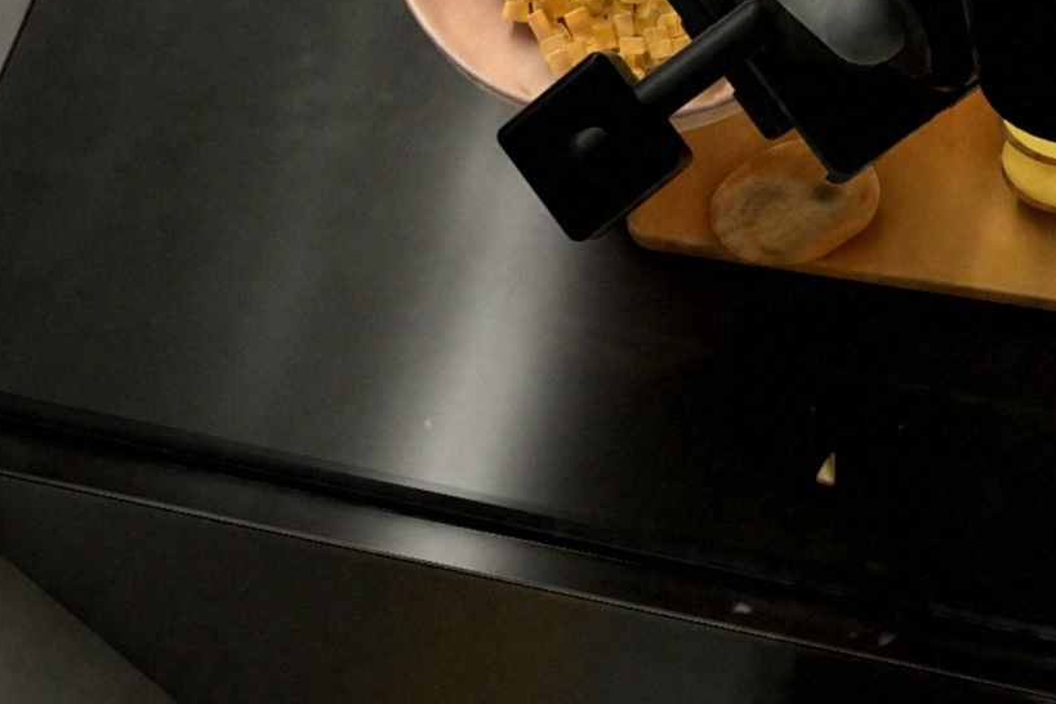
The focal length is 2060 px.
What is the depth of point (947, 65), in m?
0.520
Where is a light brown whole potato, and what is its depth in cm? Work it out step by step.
Position in the image: (767, 204)
Edges: (762, 152), (827, 252)
Apparent size = √((827 − 762)² + (252 − 152)²) = 119 px
Actual size ≈ 4.7 cm
Depth = focal length × actual size ÷ apparent size = 2060 × 4.7 ÷ 119 = 81.4 cm
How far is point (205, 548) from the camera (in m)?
0.827
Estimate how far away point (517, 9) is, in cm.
75.6
